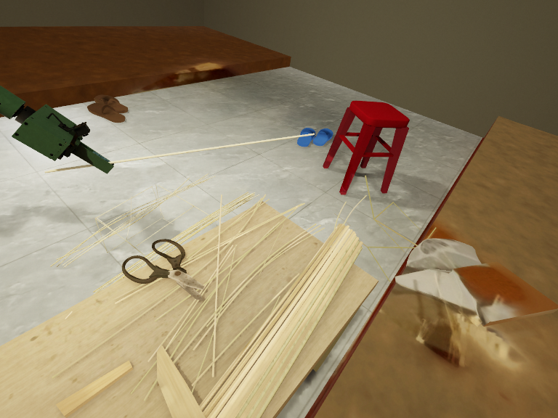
Measured from the camera, the pale wooden sticks seen at (x=244, y=398) are 38.5cm away.
The distance between the lens and the broad wooden strip seen at (x=182, y=397) is 37.8cm.
The distance between the camera and the red stool seen at (x=384, y=114) comes out to 142.5cm.
The picture puts the wooden bench seen at (x=76, y=334) at a depth of 43.9cm.
Measured from the camera, the black handled shears seen at (x=182, y=277) are 52.1cm away.
Between pixel (x=350, y=117) and pixel (x=140, y=355), the greater distance from the camera belongs to pixel (x=350, y=117).
